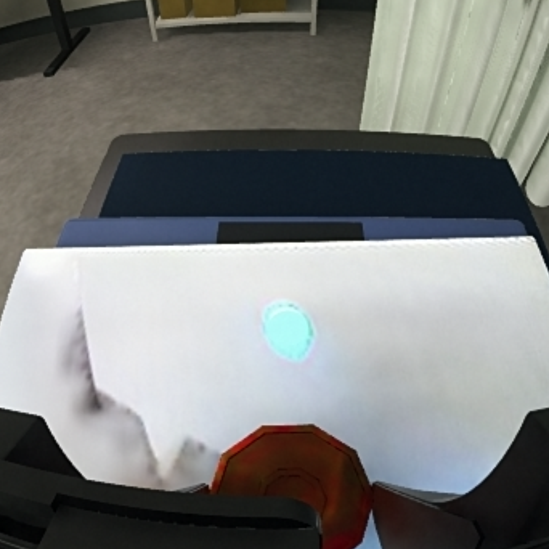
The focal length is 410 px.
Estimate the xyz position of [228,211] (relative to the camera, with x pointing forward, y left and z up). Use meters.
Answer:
(0.358, 0.040, 0.055)

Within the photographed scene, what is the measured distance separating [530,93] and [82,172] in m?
1.830

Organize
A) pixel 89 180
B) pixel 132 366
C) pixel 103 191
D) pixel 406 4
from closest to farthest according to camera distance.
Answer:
pixel 132 366 → pixel 103 191 → pixel 406 4 → pixel 89 180

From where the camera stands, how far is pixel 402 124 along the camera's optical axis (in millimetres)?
1443

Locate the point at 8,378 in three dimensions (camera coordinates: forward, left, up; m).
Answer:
(0.229, 0.175, -0.071)

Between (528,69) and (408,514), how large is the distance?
136.8 cm

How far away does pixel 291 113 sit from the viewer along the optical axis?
176.0 cm

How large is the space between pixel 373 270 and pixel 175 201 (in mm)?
196

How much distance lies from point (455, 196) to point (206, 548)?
1.261 feet

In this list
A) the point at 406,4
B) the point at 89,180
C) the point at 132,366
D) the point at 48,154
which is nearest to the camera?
the point at 132,366

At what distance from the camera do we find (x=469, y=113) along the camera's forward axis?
1.195 m

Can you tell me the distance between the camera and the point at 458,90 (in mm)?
1196

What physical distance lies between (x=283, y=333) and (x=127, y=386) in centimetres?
9.8

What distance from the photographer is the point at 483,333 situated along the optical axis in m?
0.237

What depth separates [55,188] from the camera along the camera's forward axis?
1561mm

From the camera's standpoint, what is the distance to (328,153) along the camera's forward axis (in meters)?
0.395

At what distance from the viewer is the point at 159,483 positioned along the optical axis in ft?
0.650

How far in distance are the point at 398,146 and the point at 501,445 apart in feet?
1.447

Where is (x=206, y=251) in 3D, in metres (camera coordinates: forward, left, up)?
(0.278, 0.046, 0.015)

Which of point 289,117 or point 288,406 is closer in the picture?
point 288,406

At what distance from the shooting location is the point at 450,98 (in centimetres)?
127.9

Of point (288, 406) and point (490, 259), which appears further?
point (490, 259)

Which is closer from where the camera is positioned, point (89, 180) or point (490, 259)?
point (490, 259)
